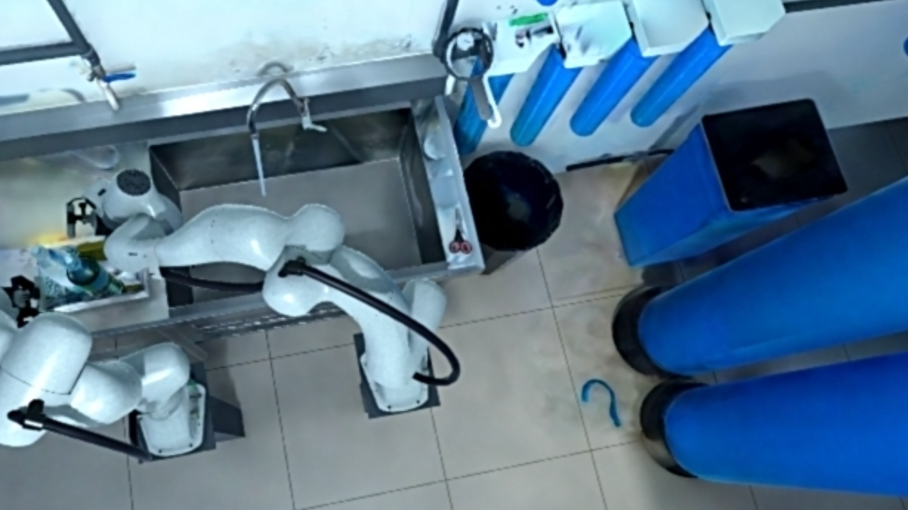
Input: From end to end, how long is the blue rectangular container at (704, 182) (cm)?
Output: My estimate is 85cm.
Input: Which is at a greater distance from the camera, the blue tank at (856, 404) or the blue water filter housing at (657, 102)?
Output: The blue water filter housing is more distant.
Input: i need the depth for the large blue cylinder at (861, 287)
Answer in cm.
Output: Looks like 152cm.
